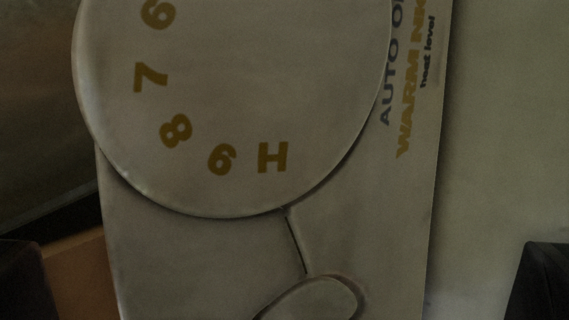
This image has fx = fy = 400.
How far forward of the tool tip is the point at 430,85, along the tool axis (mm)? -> About 17 millimetres along the axis.
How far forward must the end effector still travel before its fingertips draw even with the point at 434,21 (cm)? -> Estimated 1.9 centimetres.
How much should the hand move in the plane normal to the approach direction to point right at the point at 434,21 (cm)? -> Go 3.3 centimetres right and 4.5 centimetres up.
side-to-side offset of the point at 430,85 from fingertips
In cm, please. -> Around 3.3 centimetres right.
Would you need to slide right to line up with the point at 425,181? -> Yep
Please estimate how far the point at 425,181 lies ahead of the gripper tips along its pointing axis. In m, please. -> Around 0.015 metres forward.
